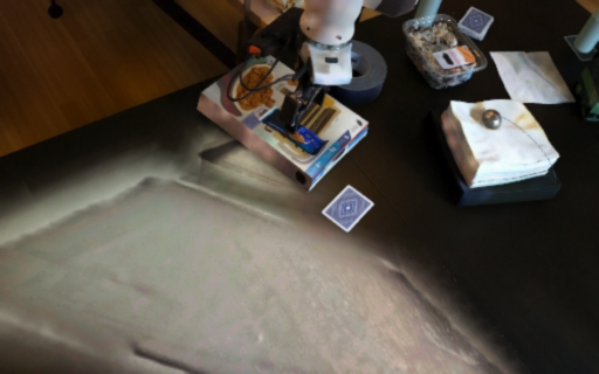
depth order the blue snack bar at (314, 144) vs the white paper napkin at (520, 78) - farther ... The white paper napkin
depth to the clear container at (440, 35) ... 137.7 cm
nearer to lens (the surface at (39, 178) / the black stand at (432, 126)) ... The surface at (39, 178)
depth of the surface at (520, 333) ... 106.0 cm
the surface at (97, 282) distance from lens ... 100.5 cm
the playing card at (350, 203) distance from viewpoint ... 116.2 cm
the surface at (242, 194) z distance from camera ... 114.2 cm
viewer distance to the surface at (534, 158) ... 117.2 cm
